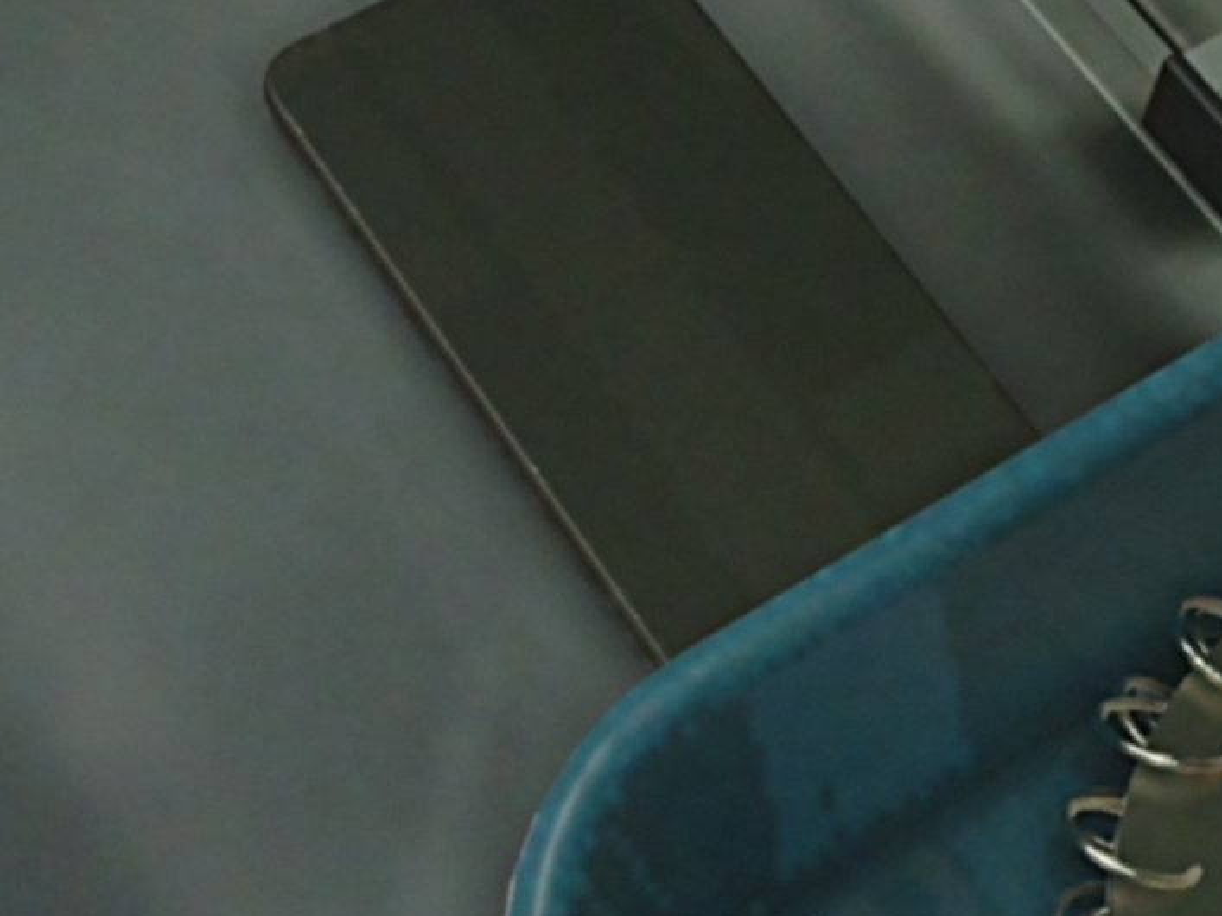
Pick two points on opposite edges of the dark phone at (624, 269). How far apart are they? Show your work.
Physical span ≈ 7.4 cm
Edge pixels: (454, 387), (810, 141)
Span in the image = sqrt((810 - 454)^2 + (387 - 141)^2) = 433 px
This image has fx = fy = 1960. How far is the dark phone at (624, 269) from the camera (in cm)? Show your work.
Distance from the camera = focal length * physical span / span in the image = 1960 * 7.4 / 433 = 33.5 cm
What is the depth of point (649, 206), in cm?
32.5
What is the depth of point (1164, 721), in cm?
27.0
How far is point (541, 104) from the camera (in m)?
0.332
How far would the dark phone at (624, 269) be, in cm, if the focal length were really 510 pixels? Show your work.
Distance from the camera = focal length * physical span / span in the image = 510 * 7.4 / 433 = 8.7 cm
